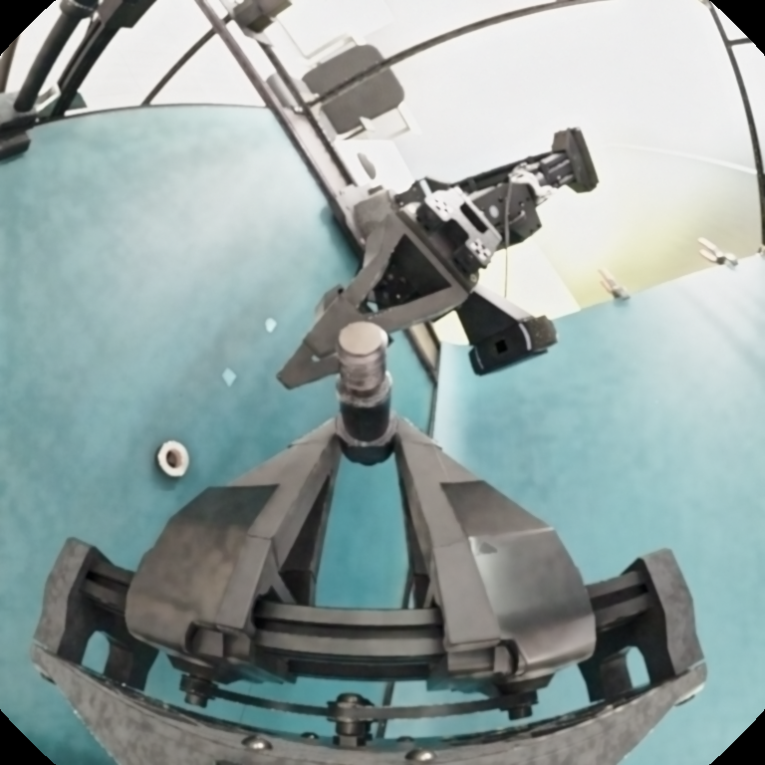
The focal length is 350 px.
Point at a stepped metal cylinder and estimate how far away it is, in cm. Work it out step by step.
Position in the image: (357, 416)
Edge pixels: (336, 393), (391, 393)
Span in the image = 391 - 336 = 55 px
Physical span ≈ 1.4 cm
Distance = focal length · physical span / span in the image = 350 · 1.4 / 55 = 8.9 cm
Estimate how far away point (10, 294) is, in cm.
12.7
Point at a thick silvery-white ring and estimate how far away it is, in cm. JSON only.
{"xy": [168, 446], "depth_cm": 21.6}
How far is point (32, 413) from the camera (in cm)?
13.5
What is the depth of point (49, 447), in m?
0.141
